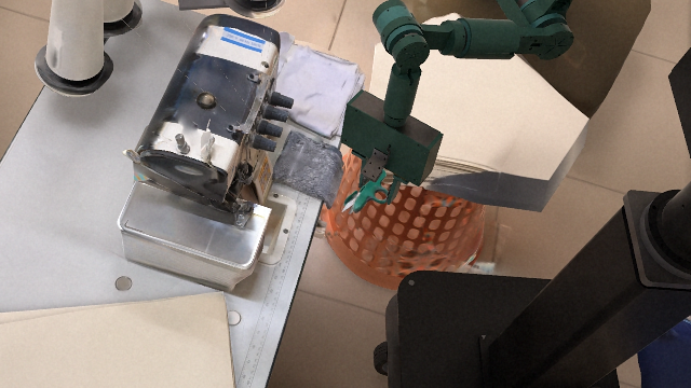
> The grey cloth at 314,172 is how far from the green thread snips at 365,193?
The segment joining the green thread snips at 365,193 and the grey cloth at 314,172 has a length of 0.13 m.
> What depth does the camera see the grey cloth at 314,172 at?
The camera sees the grey cloth at 314,172 at a depth of 1.48 m.
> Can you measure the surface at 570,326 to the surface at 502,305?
The Euclidean distance from the surface at 570,326 to the surface at 502,305 measures 0.44 m.
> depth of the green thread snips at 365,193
As far as I can tell, the green thread snips at 365,193 are 1.39 m from the camera.
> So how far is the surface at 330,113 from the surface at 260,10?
From the surface at 330,113 to the surface at 260,10 it is 0.23 m.
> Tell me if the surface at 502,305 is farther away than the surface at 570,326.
Yes.
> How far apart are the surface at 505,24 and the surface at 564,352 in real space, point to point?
The distance of the surface at 505,24 from the surface at 564,352 is about 0.56 m.
